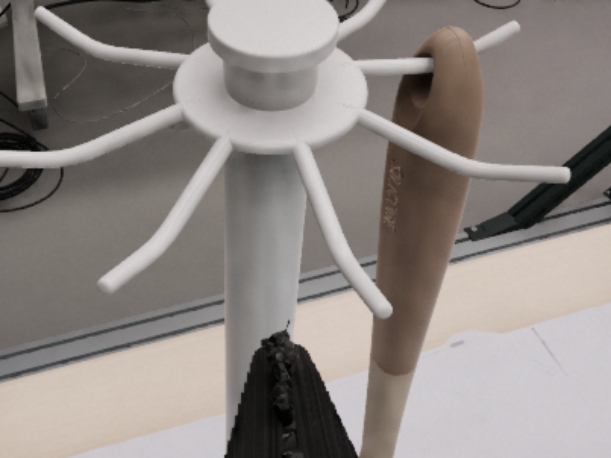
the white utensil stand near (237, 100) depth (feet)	0.5
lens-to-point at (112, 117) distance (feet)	6.1
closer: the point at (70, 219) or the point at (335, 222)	point at (335, 222)
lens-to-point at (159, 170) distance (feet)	5.7
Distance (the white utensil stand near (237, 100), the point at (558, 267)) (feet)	2.1
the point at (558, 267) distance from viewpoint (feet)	2.4
